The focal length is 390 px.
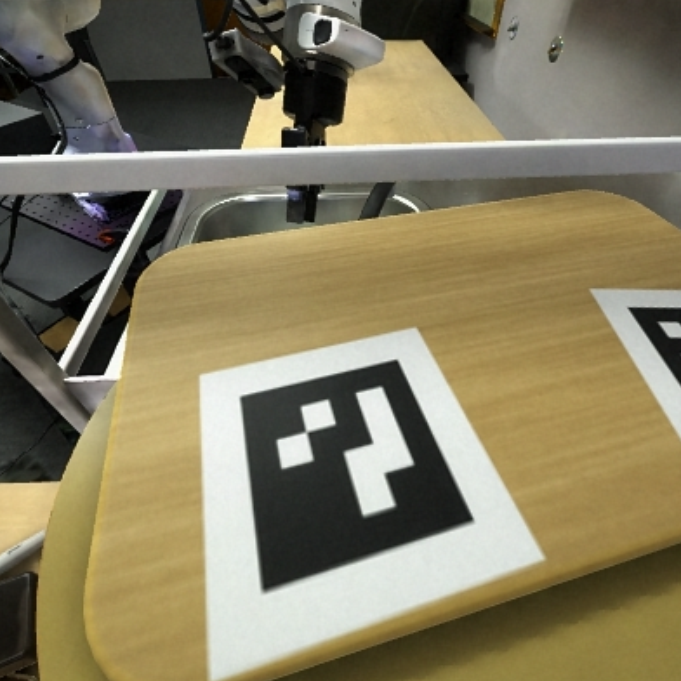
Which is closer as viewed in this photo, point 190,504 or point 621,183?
point 190,504

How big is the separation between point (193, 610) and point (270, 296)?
97 millimetres

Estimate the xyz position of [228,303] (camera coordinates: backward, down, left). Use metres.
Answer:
(-0.148, -0.015, 0.042)

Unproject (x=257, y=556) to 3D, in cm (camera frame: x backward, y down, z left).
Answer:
(-9.4, 4.8, 1.9)

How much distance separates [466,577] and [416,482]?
0.02 m

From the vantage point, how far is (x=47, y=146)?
1062 millimetres

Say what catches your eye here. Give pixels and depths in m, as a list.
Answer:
- wooden board (402,350): 0.132 m

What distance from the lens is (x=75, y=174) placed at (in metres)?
0.24

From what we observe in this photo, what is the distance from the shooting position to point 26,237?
81.5 cm

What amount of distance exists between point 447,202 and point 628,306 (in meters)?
0.67

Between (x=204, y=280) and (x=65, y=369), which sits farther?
(x=65, y=369)

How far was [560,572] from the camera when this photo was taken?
9.1 centimetres

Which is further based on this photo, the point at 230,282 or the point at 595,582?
the point at 230,282

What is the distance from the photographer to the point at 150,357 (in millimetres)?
131

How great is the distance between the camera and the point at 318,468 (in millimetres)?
107

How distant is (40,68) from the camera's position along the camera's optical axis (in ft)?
2.16

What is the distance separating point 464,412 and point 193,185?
0.22m

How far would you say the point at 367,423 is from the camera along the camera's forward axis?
0.377 feet
